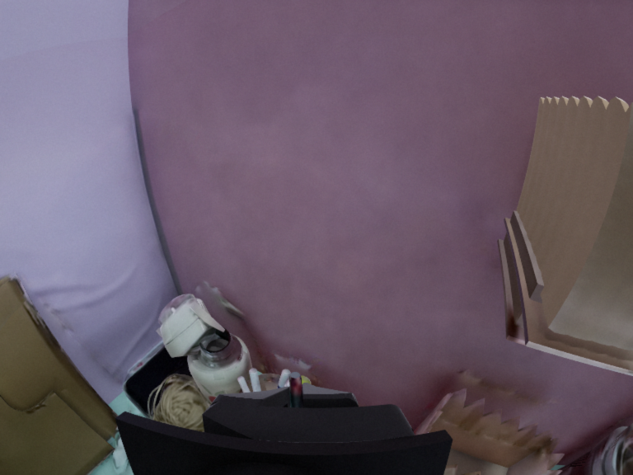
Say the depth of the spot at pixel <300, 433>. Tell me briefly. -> 0.071 m from the camera.
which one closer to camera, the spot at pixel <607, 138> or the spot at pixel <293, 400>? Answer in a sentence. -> It looks like the spot at pixel <607, 138> is nearer.
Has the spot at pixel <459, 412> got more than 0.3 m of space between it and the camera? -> no
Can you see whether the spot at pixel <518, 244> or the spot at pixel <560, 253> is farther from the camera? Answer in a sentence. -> The spot at pixel <518, 244> is farther.
